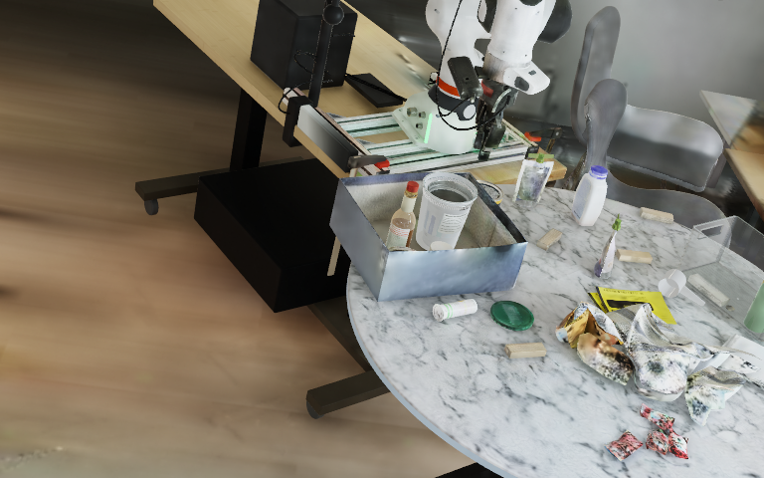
The z-distance from the camera to the crumpled orange bag is 7.0 ft.
The span of the crumpled orange bag from edge to edge is 0.3 ft.
distance from the cloth seen at (664, 355) to the crumpled orange bag seen at (576, 326) is roughly 0.6 ft
The overall length of the white bottle seen at (587, 203) works out to 0.4 ft.
The vector from the chair seen at (671, 142) to the white bottle seen at (587, 203) has a length of 4.4 ft.
Of the chair seen at (671, 142) and the wooden block seen at (519, 353), the camera is farther from the chair.
Judging from the image, the crumpled orange bag is about 0.5 ft long.
